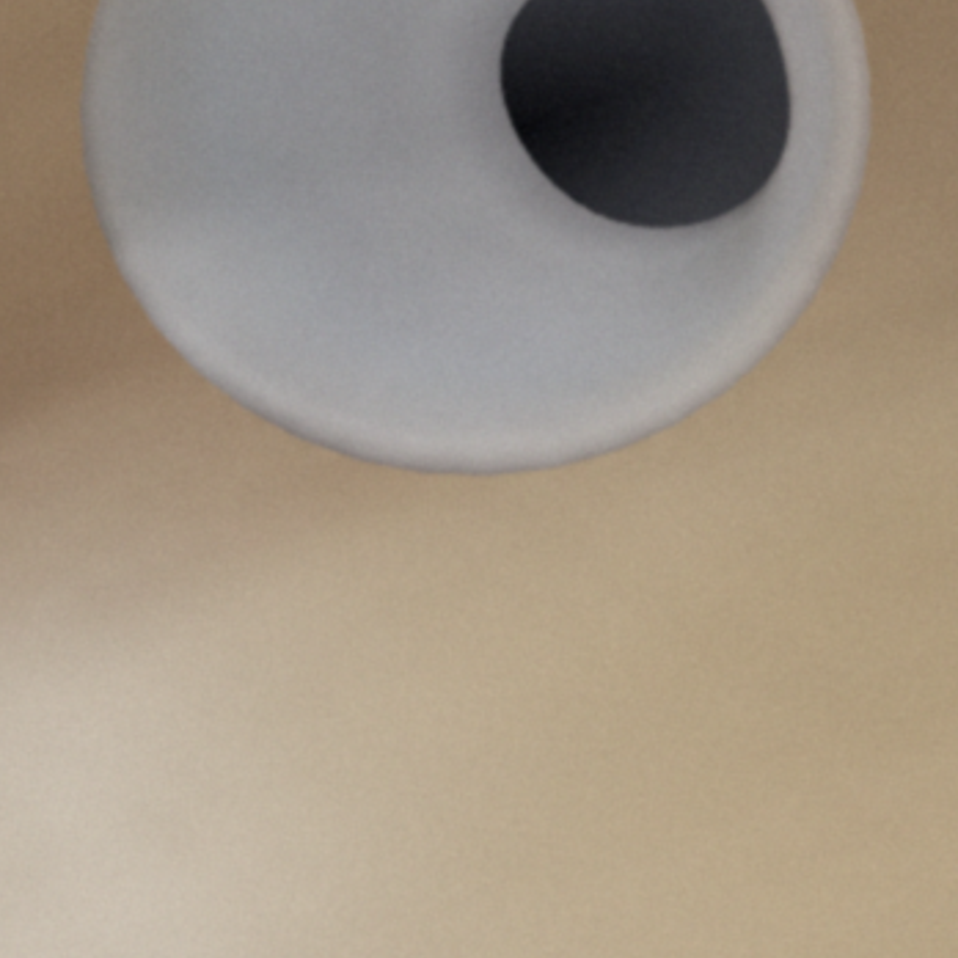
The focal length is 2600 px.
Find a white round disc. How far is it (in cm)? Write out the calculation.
Location: (477, 83)
Edge pixels: (79, 108), (869, 108)
Apparent size = 869 - 79 = 790 px
True size ~ 6.8 cm
Distance = focal length * true size / apparent size = 2600 * 6.8 / 790 = 22.4 cm
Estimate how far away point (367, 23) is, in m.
0.227
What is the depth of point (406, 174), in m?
0.222
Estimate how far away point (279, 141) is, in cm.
22.4
